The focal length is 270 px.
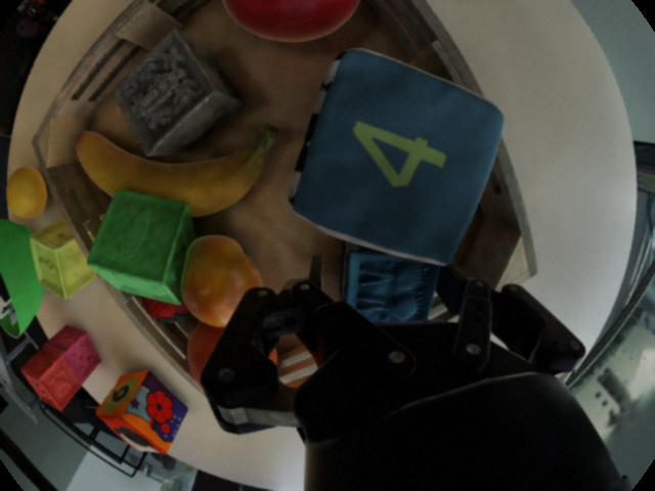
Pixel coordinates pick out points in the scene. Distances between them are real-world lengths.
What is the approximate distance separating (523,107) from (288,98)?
7.34 inches

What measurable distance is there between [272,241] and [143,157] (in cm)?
12.6

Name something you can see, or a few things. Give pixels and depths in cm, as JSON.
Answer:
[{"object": "blue block", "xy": [431, 150], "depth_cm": 9.7}, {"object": "yellow banana", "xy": [229, 184], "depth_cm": 15.0}, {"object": "grey block", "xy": [149, 94], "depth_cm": 10.8}, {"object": "red block", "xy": [58, 374], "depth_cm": 17.8}, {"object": "green block", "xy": [131, 261], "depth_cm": 12.2}, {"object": "magenta block", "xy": [76, 357], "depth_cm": 21.6}]

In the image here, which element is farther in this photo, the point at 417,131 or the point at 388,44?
the point at 388,44

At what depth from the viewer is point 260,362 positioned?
72 mm

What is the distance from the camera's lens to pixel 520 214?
13.5cm

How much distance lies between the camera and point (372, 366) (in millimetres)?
73

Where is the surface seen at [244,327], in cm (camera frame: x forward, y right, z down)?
(9.0, -3.0, 2.9)

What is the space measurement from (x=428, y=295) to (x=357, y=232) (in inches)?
2.70

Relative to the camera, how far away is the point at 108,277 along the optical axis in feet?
0.443

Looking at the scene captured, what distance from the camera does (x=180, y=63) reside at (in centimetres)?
10.5

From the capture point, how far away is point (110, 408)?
0.192m

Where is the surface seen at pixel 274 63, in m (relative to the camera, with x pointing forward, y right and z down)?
(0.150, -0.035, -0.122)

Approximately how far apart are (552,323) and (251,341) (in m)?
0.120

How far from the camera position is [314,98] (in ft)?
0.522

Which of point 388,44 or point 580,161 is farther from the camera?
point 580,161

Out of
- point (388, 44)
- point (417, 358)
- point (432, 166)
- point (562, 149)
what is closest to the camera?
point (417, 358)

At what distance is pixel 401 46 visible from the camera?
0.143 meters
